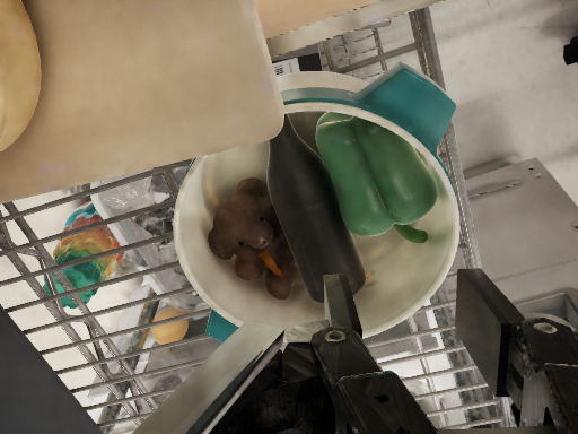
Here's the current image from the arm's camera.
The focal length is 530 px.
The green bell pepper at x=393, y=183 is located 0.076 m from the end effector's fingertips.
For the fingertips to be even with the surface at x=373, y=184, the arm must advance 0.075 m.
Depth-wise, along the approach, the surface at x=417, y=173 lies in front of the fingers by 0.076 m.
